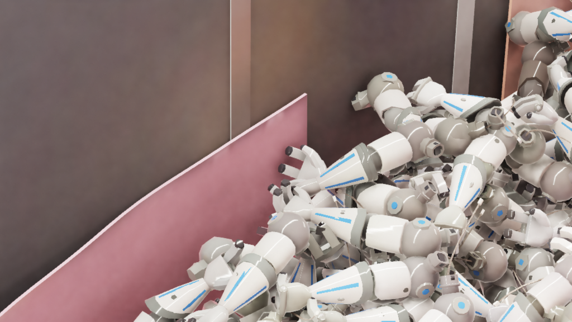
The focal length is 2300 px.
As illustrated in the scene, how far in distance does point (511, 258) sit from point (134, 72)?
0.388m

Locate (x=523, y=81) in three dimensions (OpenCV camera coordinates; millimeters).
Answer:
(226, -75, 2191)

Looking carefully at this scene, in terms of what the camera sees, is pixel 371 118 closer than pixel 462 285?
No

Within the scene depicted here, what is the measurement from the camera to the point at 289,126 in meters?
2.014

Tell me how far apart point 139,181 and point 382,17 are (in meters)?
0.312

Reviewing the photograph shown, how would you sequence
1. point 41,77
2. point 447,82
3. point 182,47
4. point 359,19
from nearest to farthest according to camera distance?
point 41,77
point 182,47
point 359,19
point 447,82

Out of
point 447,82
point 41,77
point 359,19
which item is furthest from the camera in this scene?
point 447,82

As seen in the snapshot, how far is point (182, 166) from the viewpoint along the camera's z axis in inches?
75.87

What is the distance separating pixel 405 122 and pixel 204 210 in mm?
189

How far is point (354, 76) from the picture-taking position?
2075mm

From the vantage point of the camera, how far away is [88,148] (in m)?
1.818

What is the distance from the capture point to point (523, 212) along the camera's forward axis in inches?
79.78

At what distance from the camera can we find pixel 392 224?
1.903 meters

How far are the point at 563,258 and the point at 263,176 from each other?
0.276 meters

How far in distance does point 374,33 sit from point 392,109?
0.245 feet

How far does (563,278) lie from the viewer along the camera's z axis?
1.912 meters

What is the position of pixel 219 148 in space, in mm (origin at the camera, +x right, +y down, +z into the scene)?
(-57, -11, 1950)

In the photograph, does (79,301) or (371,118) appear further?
(371,118)

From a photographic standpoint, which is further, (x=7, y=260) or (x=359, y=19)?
(x=359, y=19)

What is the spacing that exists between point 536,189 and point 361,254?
186 mm

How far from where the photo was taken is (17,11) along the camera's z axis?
5.519ft

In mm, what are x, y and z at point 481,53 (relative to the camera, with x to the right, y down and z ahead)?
(190, -104, 2237)

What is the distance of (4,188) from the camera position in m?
1.758
